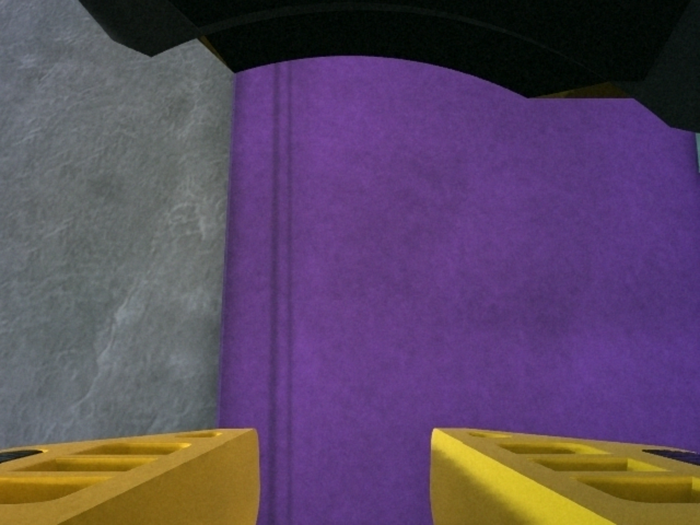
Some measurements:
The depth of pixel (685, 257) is 16.7 centimeters.
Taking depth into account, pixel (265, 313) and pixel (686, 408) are 11.7 centimeters apart.
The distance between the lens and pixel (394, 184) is 17.2 centimeters.
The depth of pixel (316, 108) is 18.3 centimeters.
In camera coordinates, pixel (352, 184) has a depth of 17.2 centimeters.
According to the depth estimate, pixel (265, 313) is 15.4 centimeters from the camera.
